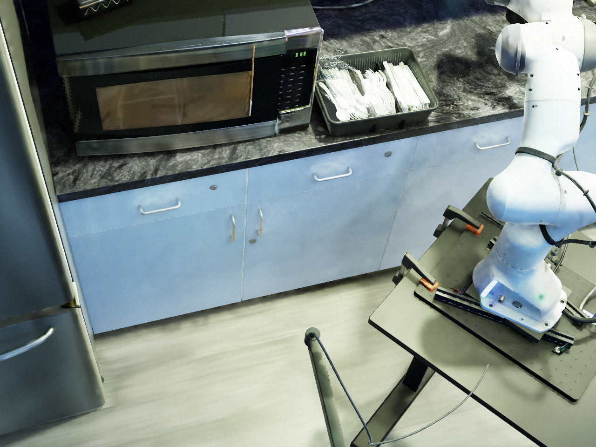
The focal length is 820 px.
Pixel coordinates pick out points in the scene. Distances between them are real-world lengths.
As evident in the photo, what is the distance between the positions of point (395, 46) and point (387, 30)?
0.069 metres

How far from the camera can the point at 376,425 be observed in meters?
2.421

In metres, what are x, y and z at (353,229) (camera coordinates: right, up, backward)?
(0.173, -0.018, -2.538)

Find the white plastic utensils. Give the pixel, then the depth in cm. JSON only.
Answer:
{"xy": [337, 81], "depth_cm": 217.0}

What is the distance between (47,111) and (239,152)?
0.514m

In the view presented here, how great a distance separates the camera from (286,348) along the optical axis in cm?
266.0

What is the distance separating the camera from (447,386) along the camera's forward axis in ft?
8.617

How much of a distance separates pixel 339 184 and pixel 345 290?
59.8 cm

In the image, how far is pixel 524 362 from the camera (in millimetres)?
1861

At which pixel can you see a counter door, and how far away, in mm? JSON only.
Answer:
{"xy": [186, 266], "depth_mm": 2427}

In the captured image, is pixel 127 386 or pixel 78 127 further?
pixel 127 386

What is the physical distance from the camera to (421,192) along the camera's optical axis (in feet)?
8.141

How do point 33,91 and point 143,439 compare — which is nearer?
point 33,91

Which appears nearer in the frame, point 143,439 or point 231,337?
point 143,439

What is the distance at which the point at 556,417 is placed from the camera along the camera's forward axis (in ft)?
5.927

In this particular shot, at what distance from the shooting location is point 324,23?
2.409 metres

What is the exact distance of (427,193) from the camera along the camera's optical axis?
2494mm

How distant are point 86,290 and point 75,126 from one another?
61.3 cm

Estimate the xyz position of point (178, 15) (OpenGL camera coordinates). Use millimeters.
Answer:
(-275, 477, -1871)
